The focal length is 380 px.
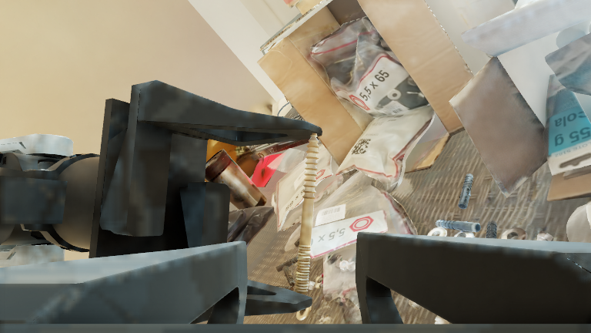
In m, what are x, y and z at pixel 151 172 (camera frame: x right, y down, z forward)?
(-0.068, 0.003, 0.177)

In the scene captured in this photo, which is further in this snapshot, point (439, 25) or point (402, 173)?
point (402, 173)

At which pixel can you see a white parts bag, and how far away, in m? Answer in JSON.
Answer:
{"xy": [375, 146], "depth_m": 0.583}

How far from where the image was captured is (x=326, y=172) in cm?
66.3

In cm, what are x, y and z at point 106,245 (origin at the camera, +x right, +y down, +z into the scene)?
(-9.0, 3.8, 18.0)

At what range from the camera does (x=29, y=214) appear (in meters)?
0.166

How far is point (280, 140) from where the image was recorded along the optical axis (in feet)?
0.611

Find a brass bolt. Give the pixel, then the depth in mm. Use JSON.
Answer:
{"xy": [308, 209], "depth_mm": 155}

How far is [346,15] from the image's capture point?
66.5 centimetres

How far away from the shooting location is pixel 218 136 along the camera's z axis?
0.641ft

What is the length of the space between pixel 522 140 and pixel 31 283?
1.456 feet

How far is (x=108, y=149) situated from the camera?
18.2 centimetres

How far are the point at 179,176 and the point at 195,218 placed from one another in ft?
0.092

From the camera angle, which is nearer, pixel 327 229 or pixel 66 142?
pixel 66 142

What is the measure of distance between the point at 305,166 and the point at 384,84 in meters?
0.287

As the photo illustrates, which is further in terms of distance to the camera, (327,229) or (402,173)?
(402,173)

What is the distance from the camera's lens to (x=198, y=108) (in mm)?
164

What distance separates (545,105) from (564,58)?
62 mm

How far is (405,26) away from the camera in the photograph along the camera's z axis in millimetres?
501
